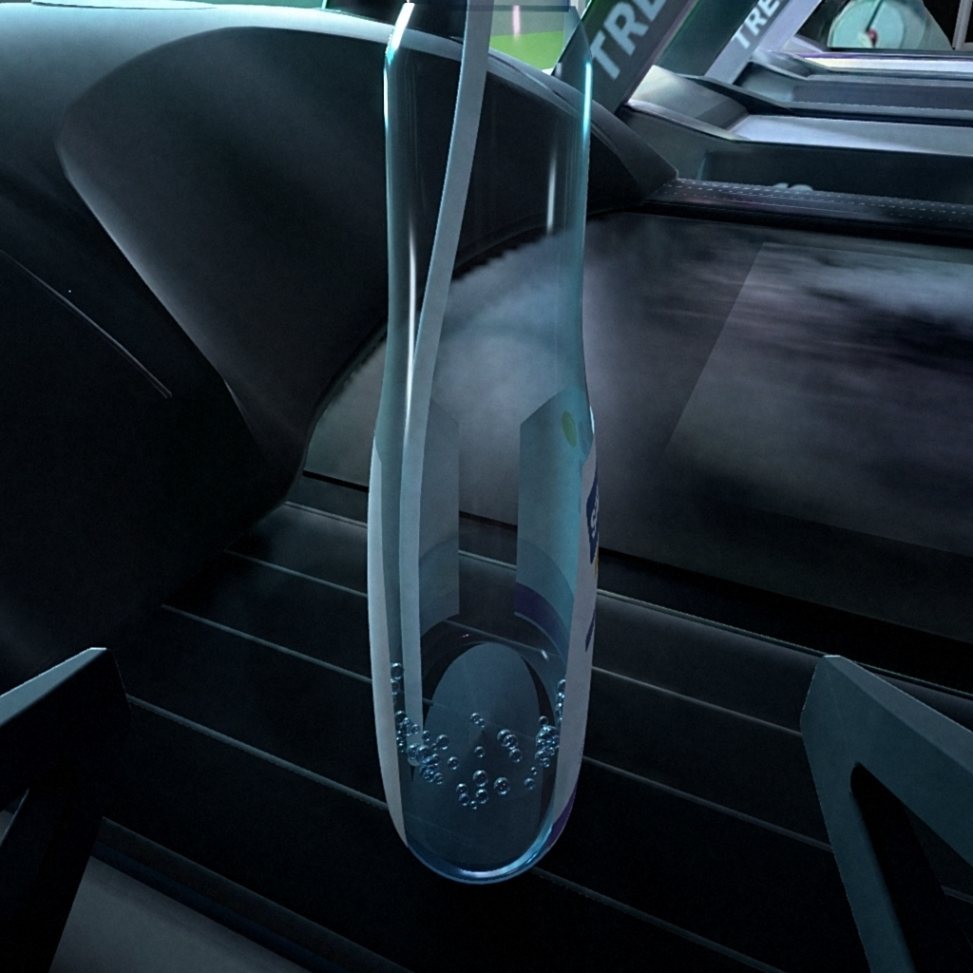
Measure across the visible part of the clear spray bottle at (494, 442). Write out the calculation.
True size ~ 4.1 cm
Edge pixels: (373, 442), (594, 442)
Size in the image = 594 - 373 = 221 px
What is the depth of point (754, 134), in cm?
156.3
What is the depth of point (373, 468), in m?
0.14
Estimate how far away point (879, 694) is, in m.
0.09
